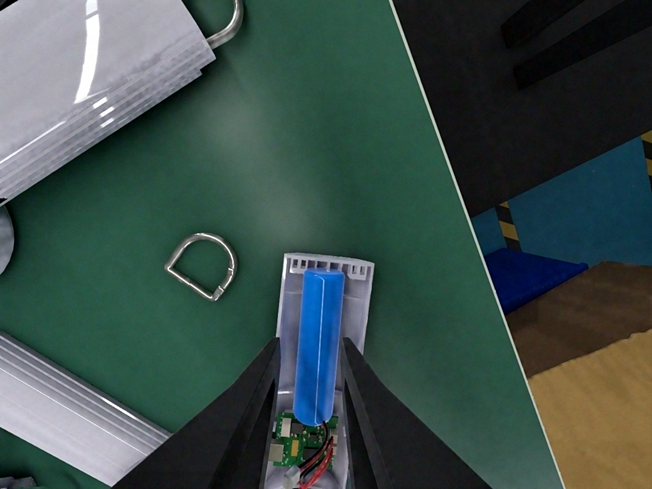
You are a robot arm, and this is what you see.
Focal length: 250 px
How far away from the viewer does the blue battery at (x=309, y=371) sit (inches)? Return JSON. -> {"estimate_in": 4.3}
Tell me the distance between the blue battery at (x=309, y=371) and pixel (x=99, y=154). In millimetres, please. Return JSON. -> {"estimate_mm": 133}
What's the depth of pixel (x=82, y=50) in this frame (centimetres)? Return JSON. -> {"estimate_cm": 7.8}
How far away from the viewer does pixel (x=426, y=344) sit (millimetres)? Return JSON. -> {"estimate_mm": 139}
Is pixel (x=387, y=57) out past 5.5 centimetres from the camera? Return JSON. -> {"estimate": true}
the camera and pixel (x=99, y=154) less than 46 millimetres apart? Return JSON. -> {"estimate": false}
